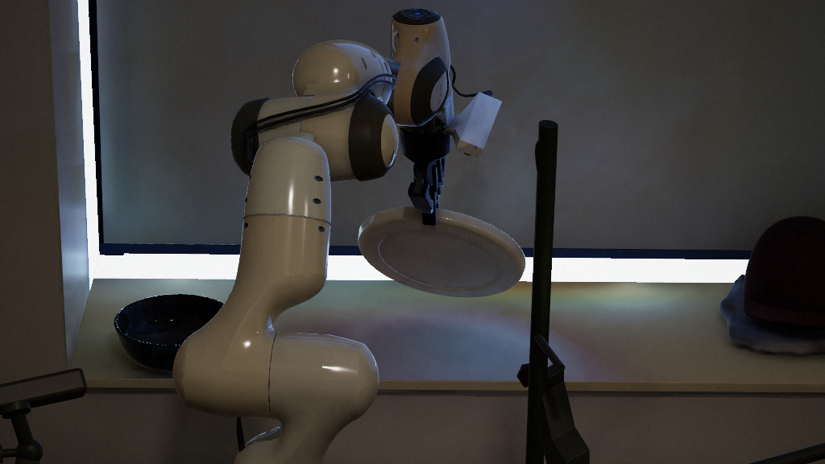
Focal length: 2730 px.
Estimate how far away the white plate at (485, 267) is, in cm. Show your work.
Actual size ≈ 26.1 cm
Opposite edges: (358, 235), (525, 268)
Size in the image = √((525 − 358)² + (268 − 235)²) = 170 px
Depth = focal length × actual size / size in the image = 2730 × 26.1 / 170 = 419.1 cm
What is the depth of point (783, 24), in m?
4.350
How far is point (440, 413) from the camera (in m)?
4.226
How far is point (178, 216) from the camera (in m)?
4.496
